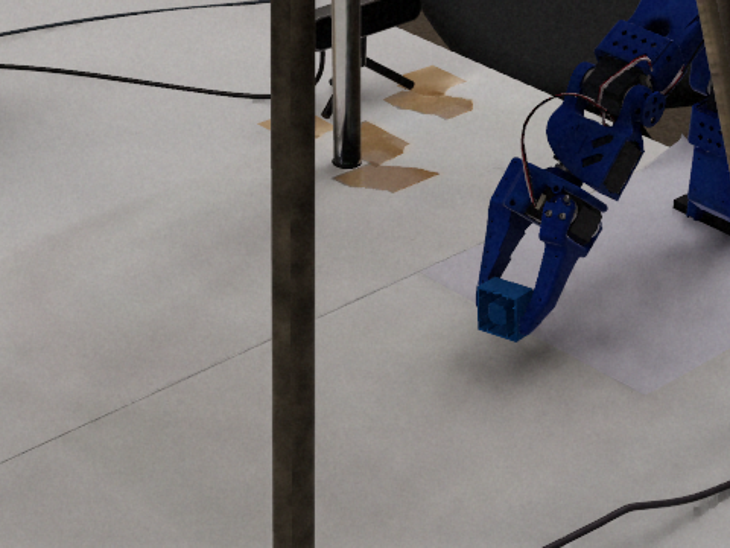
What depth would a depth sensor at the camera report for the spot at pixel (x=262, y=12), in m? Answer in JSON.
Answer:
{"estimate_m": 1.84}
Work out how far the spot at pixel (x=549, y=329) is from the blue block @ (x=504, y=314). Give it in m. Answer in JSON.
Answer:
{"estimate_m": 0.08}
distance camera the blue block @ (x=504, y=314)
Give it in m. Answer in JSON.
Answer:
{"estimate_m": 1.30}
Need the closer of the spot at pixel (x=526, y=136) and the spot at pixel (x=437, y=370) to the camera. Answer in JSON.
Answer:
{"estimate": "spot at pixel (x=437, y=370)"}
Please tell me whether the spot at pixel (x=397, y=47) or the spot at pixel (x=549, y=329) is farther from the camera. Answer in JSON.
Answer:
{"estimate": "spot at pixel (x=397, y=47)"}
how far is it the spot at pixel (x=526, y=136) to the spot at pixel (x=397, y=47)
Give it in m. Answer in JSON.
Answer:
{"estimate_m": 0.20}
